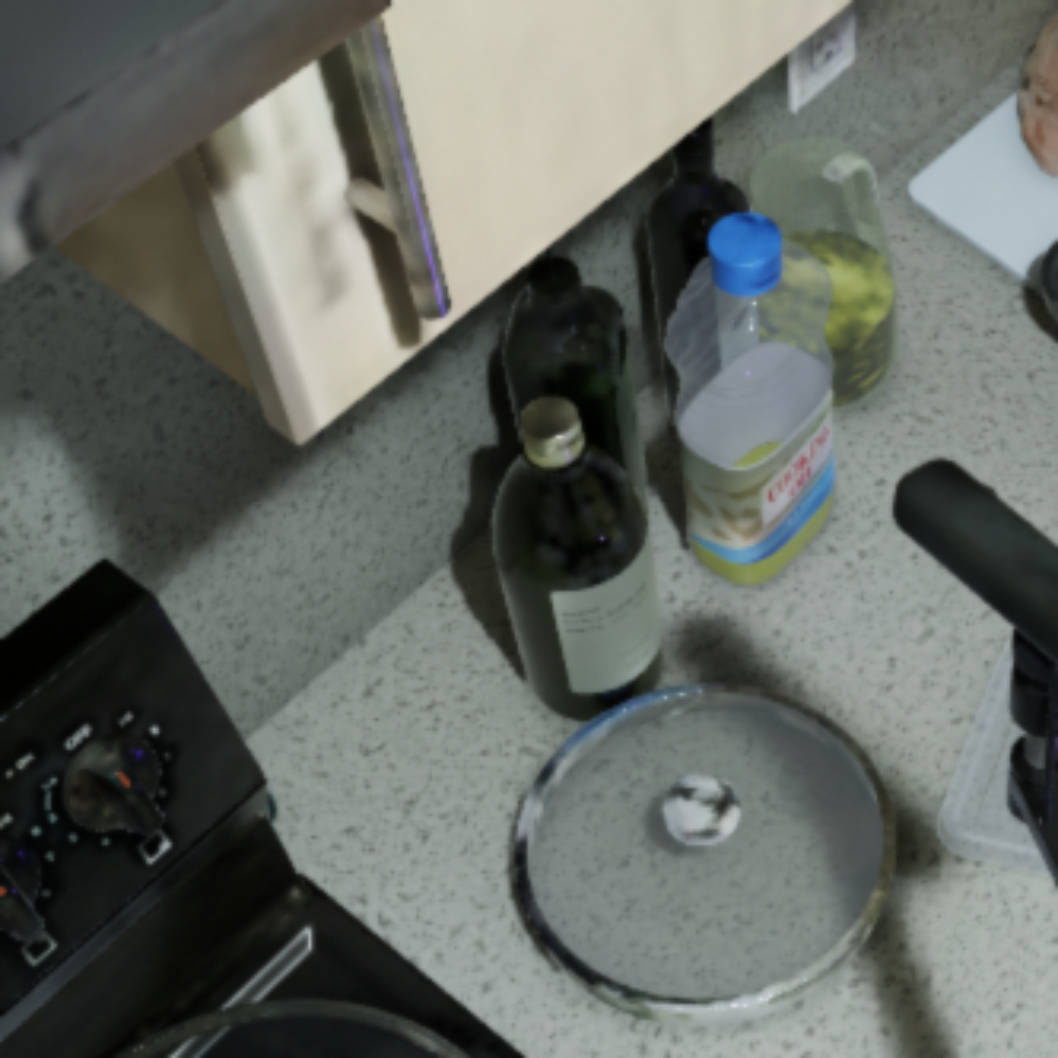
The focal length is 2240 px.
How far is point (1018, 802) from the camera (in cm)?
92.8
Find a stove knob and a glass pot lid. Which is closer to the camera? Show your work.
Stove knob: pixel (112, 786), depth ~ 105.6 cm
Glass pot lid: pixel (665, 881), depth ~ 129.8 cm
Depths: 105.6 < 129.8
Answer: stove knob
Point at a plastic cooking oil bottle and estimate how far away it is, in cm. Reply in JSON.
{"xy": [764, 430], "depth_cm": 133.9}
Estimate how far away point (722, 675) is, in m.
1.429
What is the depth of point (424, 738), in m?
1.407
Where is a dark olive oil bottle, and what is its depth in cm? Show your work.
Position in the image: (563, 484)
Opposite edges: (499, 575), (651, 537)
Size in the image = sqrt((651 - 499)**2 + (575 - 537)**2) = 157 px
True size ~ 9.1 cm
Distance from the camera = focal length * true size / size in the image = 2240 * 9.1 / 157 = 129.8 cm
